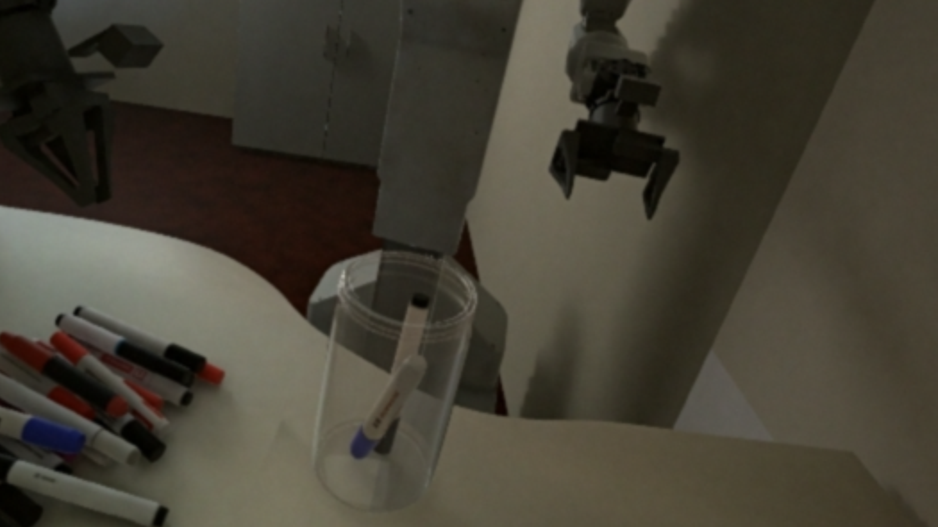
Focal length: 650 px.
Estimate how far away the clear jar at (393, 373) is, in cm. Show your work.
Real size: about 19.1 cm
Opposite edges: (370, 514), (413, 254)
Apparent size = sqrt((413 - 370)^2 + (514 - 254)^2) = 264 px
Distance = focal length * real size / apparent size = 650 * 19.1 / 264 = 47.0 cm
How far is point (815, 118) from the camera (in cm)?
78.5
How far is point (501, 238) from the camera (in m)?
2.255
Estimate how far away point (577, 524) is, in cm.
50.4
